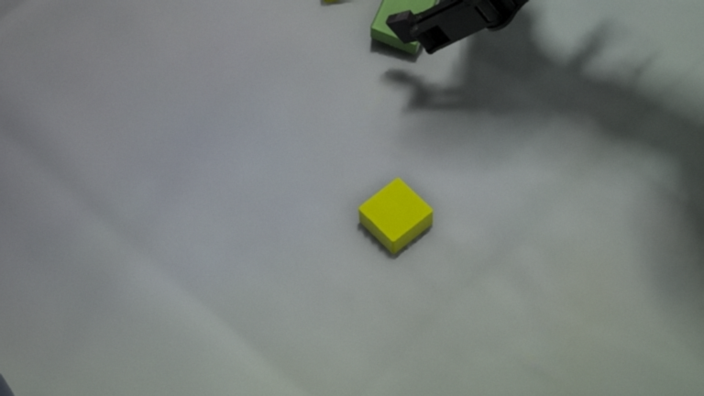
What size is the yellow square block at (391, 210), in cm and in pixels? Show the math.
True size ≈ 3.3 cm
Opposite edges: (375, 194), (416, 236)
Size in pixels = √((416 − 375)² + (236 − 194)²) = 59 px
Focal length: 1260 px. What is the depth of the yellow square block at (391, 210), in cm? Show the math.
Distance from the camera = focal length × true size ÷ size in pixels = 1260 × 3.3 ÷ 59 = 70.5 cm
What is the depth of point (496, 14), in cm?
69.1
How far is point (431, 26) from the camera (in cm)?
70.1
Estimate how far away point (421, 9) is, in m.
0.764
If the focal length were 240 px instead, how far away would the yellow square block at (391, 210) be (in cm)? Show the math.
Distance from the camera = focal length × true size ÷ size in pixels = 240 × 3.3 ÷ 59 = 13.4 cm
